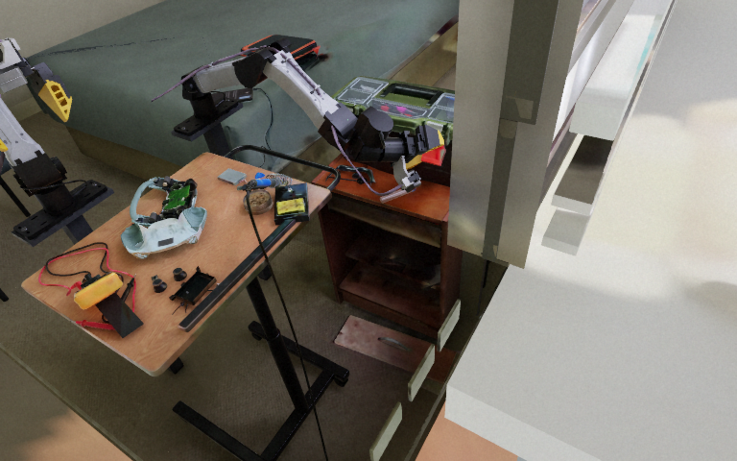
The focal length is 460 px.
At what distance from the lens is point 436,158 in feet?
3.719

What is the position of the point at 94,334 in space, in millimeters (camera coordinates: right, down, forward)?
(-481, 183, 809)

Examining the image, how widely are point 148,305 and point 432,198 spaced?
0.715 m

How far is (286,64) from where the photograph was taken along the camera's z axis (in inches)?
40.04

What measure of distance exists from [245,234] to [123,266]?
24.7cm

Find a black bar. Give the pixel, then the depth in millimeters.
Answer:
[187,325], 790 millimeters

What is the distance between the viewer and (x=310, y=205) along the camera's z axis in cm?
101.8

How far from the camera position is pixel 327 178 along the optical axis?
1.292 meters

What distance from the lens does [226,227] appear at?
3.245 feet

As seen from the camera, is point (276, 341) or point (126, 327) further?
point (276, 341)

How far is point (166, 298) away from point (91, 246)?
26.8 centimetres

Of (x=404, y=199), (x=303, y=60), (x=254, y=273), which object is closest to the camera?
(x=254, y=273)

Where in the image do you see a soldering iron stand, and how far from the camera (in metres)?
(284, 192), 1.031 metres

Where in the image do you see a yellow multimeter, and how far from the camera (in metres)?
[100,287], 0.753 metres

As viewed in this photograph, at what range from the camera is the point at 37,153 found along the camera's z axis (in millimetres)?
955

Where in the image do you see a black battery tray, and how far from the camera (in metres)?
(205, 281), 0.874 metres

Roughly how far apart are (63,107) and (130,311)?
1.164 ft

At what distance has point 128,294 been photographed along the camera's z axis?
865 millimetres

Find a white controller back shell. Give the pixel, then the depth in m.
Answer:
(152, 235), 0.952 m

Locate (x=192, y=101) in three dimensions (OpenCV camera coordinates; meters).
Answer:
(-0.482, -0.354, 1.261)

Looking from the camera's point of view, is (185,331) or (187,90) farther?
(187,90)

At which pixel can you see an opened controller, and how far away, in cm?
[187,197], 105.3 cm

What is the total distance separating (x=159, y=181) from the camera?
1.080 m
